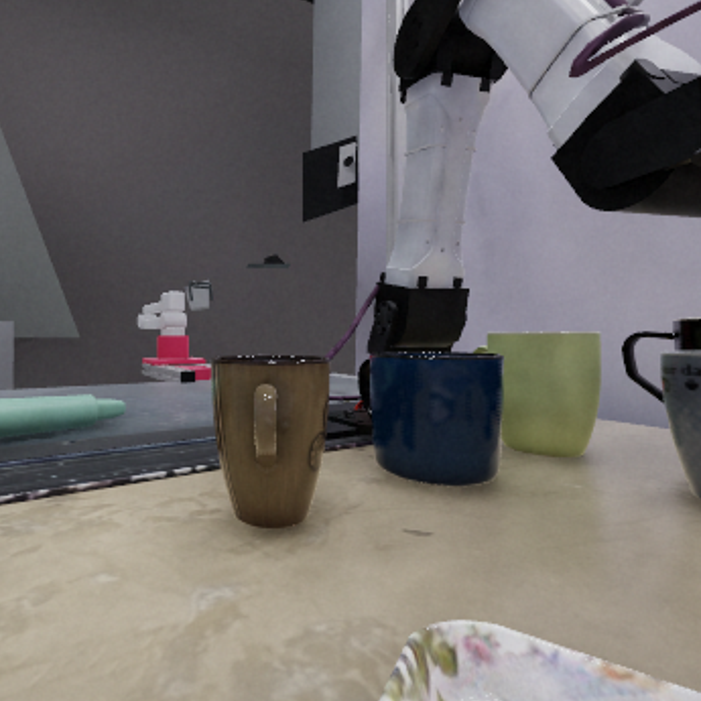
How much larger is the depth of point (677, 281) than that of point (212, 669)? I need it in cm. Digits only.
50

Could you estimate how far point (210, 427) is from the camera? I need it in cm. Digits only.
40

Does point (476, 269) lie farther from the camera than point (450, 88)? Return a boolean.
True

how far away is point (391, 624) from the camera in this shot
I need it in cm. Digits only.
16

